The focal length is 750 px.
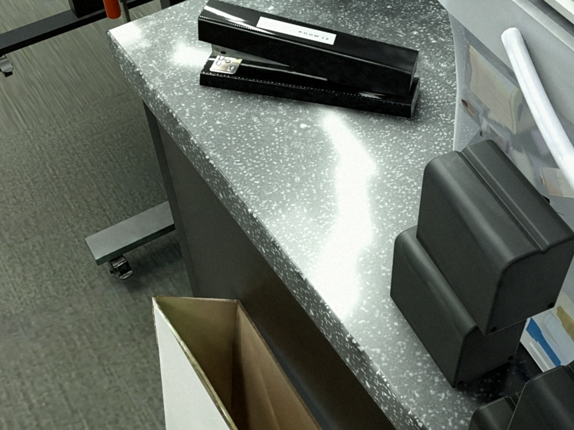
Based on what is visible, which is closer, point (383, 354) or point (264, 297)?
point (383, 354)

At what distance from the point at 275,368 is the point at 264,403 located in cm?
7.5

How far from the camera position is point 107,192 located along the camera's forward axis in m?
1.708

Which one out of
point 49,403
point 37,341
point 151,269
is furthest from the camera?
point 151,269

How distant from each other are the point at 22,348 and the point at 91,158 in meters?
0.515

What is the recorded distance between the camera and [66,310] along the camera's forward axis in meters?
1.504

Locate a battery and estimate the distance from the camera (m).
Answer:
(471, 200), 0.340 m

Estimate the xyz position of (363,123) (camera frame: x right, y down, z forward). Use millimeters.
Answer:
(56, -67, 549)

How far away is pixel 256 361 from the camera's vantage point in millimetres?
732

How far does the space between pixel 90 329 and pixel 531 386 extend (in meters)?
1.274

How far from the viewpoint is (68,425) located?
1342 millimetres

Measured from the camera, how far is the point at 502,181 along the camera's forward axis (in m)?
0.346

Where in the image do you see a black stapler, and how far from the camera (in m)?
(312,52), 0.536 m

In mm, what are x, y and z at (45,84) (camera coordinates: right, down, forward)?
(-633, -344, 1976)

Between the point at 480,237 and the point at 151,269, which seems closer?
the point at 480,237

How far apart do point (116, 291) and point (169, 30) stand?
974 millimetres

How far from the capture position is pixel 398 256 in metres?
0.410

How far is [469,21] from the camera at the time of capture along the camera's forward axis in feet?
0.948

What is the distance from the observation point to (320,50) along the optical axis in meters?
0.532
